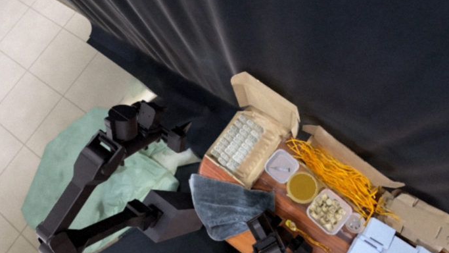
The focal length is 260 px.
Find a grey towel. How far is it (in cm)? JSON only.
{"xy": [217, 214], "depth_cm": 91.9}
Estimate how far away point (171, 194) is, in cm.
114.0
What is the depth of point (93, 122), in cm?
169.7
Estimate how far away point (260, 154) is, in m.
0.983
